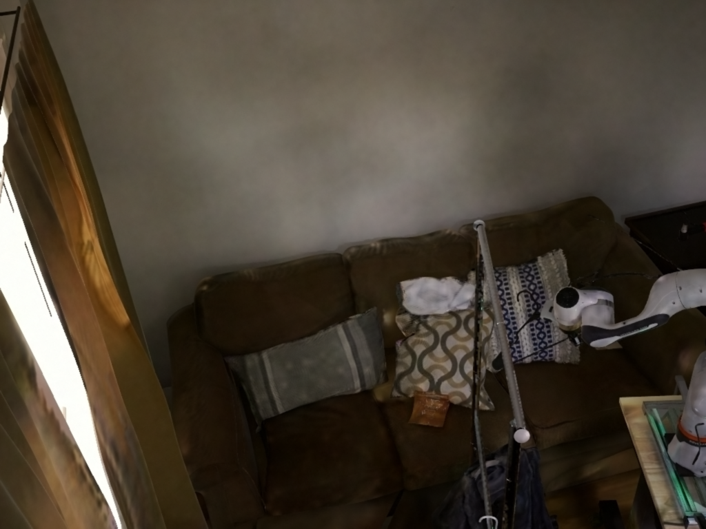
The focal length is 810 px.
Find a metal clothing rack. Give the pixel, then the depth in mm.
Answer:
(517, 430), 1730 mm

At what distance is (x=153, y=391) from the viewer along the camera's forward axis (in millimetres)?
2200

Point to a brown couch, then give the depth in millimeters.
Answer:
(335, 463), 3163 millimeters

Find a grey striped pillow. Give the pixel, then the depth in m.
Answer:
(271,386), 3.355 m

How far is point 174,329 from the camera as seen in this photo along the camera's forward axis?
3.501 metres

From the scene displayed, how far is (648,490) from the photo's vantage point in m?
2.707

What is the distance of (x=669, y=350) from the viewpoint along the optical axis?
10.809 feet

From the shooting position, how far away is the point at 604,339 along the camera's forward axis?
7.971ft

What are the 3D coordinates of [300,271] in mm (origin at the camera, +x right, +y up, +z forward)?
(-225, -31, 3517)

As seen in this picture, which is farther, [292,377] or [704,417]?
[292,377]

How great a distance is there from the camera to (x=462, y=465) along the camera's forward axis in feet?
10.363

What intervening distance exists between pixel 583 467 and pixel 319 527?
44.97 inches

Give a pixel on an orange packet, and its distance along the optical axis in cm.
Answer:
[430, 414], 328.5 cm

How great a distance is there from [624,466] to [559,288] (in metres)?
0.825

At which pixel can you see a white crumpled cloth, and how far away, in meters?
[418, 296], 3.449 meters

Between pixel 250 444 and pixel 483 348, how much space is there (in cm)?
103.0

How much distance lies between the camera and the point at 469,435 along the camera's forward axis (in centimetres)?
321.1

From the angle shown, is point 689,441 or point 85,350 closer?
point 85,350

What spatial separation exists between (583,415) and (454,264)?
82.9 centimetres

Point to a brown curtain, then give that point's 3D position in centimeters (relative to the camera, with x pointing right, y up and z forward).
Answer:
(103,296), at (-61.7, -7.9, 201.0)

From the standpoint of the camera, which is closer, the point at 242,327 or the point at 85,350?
the point at 85,350

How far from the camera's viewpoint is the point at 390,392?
3.420 metres

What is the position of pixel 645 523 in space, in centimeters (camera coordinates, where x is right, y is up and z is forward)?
(103.4, -91.4, 287.5)
